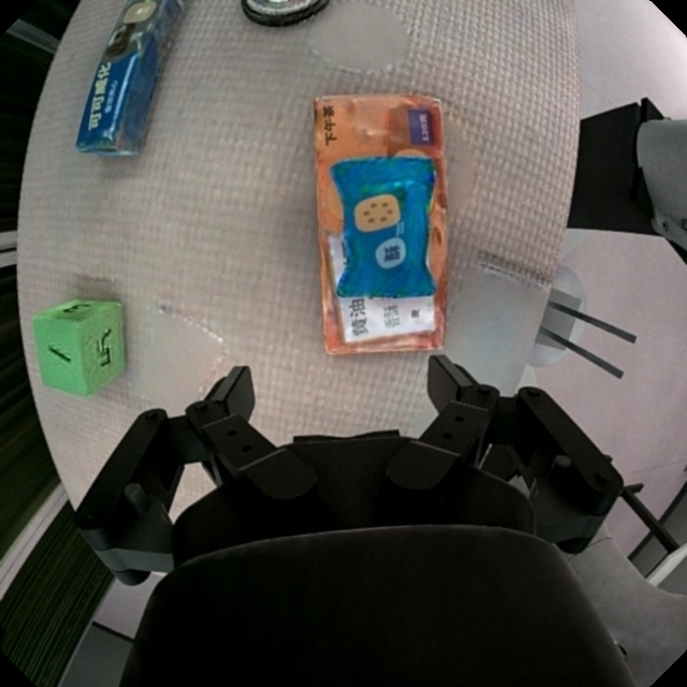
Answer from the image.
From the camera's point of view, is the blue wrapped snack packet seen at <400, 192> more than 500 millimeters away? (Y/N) N
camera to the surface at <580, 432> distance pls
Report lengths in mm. Its depth is about 74 millimeters.
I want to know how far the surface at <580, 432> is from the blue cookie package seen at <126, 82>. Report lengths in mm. Estimated: 365 millimeters.
